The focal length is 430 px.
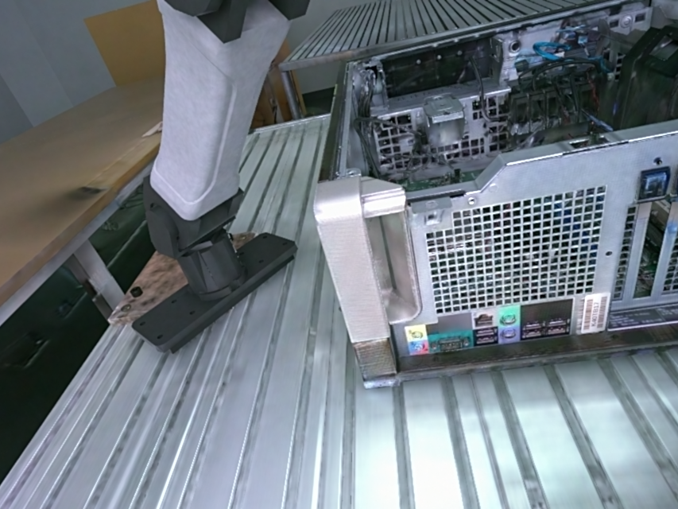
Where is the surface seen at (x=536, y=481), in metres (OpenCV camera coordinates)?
(0.130, 0.149, 0.282)

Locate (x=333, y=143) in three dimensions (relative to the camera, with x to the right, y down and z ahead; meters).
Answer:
(-0.004, -0.089, 0.345)

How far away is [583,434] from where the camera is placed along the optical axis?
0.300 m

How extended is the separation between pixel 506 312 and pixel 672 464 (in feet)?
0.429

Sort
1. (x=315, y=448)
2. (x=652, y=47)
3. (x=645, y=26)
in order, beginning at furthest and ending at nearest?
(x=645, y=26)
(x=652, y=47)
(x=315, y=448)

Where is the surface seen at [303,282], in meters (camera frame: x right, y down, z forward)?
(-0.042, 0.033, 0.501)

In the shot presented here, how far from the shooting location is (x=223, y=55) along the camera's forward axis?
9.42 inches

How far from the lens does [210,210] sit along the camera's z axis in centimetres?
41.4

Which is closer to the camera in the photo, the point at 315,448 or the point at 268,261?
the point at 315,448

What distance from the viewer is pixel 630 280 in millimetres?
323

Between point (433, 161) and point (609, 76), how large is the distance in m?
0.238

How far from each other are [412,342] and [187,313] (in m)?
0.252

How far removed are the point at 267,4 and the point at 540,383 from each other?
1.056ft

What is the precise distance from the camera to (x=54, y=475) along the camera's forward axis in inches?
14.09

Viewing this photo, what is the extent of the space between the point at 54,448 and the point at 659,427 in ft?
1.564

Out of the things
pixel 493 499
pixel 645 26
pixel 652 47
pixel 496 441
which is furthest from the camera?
pixel 645 26

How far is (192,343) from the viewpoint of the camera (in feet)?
1.495

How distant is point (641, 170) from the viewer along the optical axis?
25.3 cm

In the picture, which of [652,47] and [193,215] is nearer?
[193,215]

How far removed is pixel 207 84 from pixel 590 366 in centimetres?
34.0

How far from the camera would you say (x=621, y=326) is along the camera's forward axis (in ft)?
1.074

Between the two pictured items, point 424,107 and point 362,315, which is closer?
point 362,315

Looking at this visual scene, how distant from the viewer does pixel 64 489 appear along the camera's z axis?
344 mm
